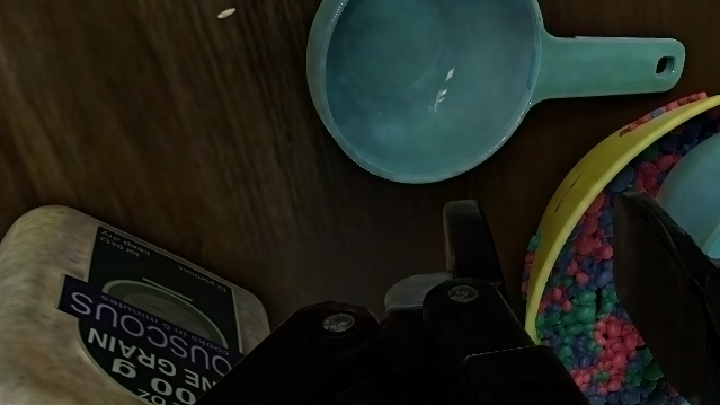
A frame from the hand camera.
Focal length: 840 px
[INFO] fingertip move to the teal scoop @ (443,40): 0.9 cm to the left, 1.4 cm up, 14.5 cm forward
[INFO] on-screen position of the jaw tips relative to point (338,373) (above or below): above
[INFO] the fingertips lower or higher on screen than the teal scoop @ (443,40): lower
